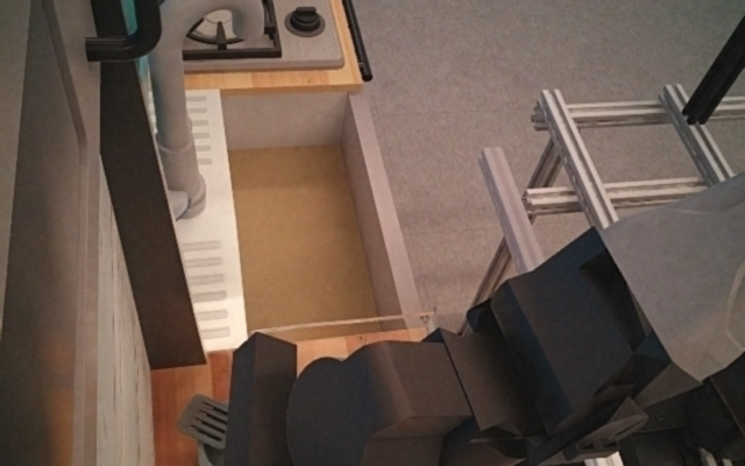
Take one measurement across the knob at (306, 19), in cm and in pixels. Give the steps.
Real span: about 3.5 cm
Endpoints: (290, 19), (320, 19)
Apparent span = 320 - 290 = 30 px
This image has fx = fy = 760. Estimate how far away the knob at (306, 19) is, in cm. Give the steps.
Depth = focal length * real span / apparent span = 760 * 3.5 / 30 = 88.7 cm
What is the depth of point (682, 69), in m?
1.80
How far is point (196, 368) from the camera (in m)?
0.64
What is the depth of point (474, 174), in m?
1.52
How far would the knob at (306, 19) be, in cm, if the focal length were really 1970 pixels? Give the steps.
Depth = focal length * real span / apparent span = 1970 * 3.5 / 30 = 229.8 cm
